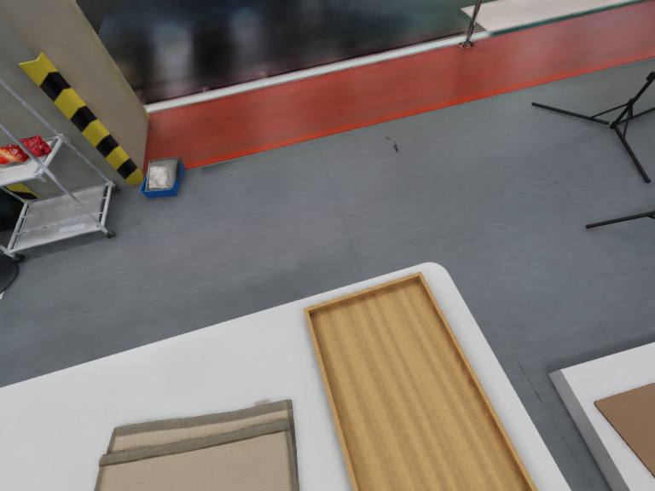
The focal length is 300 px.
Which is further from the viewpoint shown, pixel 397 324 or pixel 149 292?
pixel 149 292

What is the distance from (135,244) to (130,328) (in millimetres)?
530

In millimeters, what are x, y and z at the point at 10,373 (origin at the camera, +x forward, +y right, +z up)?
(1443, -1499, -607)

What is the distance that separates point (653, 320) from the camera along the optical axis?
52.05 inches

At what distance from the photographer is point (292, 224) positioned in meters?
1.774

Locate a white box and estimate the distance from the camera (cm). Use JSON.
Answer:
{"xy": [623, 477], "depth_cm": 98.4}

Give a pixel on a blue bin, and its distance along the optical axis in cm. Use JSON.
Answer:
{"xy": [173, 191], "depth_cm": 194.4}

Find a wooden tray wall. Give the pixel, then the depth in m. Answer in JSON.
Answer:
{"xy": [506, 441], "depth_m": 0.482}

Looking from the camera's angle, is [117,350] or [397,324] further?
[117,350]

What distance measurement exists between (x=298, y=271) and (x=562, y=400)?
4.061 ft

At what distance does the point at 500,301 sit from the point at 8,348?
2403 mm

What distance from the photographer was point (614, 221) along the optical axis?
1503mm

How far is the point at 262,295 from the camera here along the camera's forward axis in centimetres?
154.8

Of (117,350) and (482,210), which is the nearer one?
(117,350)

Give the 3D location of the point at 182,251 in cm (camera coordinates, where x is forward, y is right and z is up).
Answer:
(173.7, -82.9, -3.6)

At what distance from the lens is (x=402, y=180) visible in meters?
1.884

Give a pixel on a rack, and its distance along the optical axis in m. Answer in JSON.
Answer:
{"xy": [78, 203], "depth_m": 1.622}

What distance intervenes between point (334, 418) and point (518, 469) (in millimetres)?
290

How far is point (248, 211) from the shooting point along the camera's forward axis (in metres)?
1.855

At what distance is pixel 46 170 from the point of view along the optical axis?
1463mm

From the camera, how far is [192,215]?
1.880 metres
